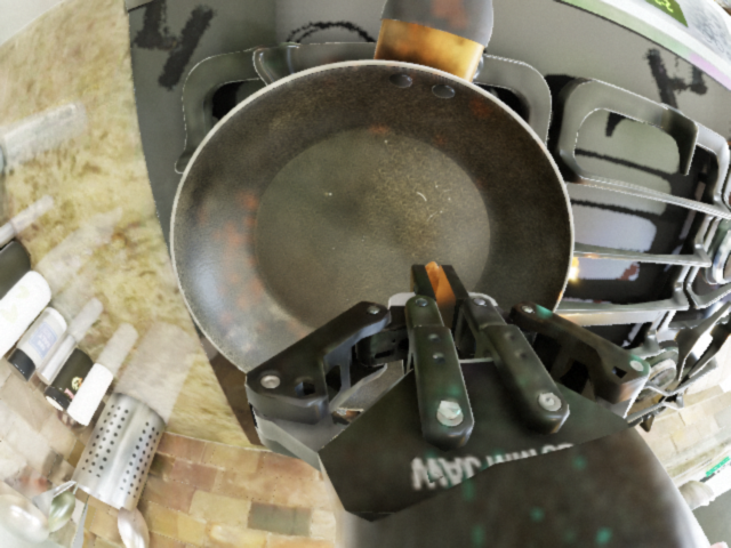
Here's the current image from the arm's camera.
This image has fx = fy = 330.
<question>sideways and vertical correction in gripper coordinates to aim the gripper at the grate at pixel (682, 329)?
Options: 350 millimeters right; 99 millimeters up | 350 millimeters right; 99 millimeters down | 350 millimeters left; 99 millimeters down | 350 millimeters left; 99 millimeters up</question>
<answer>350 millimeters right; 99 millimeters down</answer>
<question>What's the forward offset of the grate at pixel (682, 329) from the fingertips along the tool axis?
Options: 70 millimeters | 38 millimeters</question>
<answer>70 millimeters</answer>
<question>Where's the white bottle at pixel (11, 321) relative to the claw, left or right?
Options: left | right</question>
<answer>left</answer>
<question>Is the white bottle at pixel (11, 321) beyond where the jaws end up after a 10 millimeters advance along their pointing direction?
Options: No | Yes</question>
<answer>Yes</answer>
